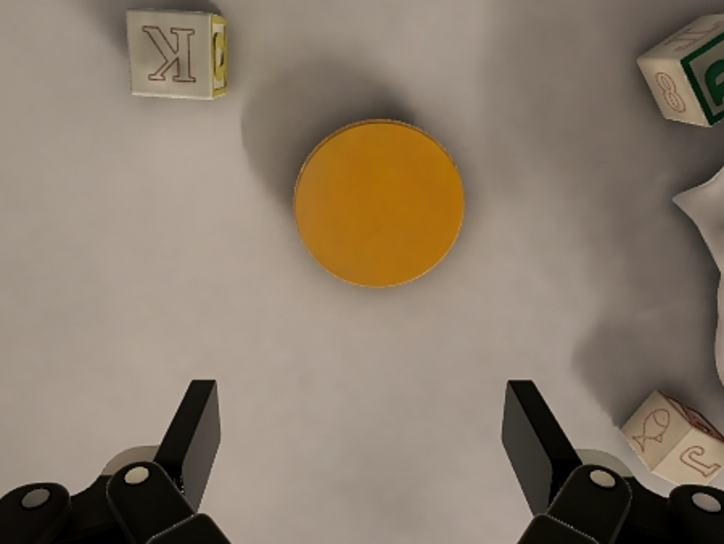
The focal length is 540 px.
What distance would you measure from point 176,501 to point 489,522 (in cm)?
25.5

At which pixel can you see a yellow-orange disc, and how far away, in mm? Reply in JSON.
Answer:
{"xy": [385, 206], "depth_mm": 225}

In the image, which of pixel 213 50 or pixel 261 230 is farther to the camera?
pixel 261 230

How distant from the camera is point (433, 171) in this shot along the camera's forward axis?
220 millimetres

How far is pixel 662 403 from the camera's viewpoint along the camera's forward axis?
0.282 meters

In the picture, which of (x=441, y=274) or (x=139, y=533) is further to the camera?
(x=441, y=274)

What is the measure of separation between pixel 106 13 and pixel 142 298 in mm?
127

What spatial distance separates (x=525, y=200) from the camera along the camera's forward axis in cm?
24.8

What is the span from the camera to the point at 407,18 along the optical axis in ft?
0.707

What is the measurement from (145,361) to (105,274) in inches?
1.93

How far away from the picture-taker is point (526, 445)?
146mm

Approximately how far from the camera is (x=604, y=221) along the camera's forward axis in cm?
25.4

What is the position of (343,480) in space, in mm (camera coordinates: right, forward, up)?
(-11, 305, -114)

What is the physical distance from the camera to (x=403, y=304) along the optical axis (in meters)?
0.265

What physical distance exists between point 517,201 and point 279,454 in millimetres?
180

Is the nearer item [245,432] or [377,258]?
[377,258]

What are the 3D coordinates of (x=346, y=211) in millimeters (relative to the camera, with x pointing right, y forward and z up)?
(-7, 225, 25)

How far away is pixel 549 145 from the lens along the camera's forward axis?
0.783 ft
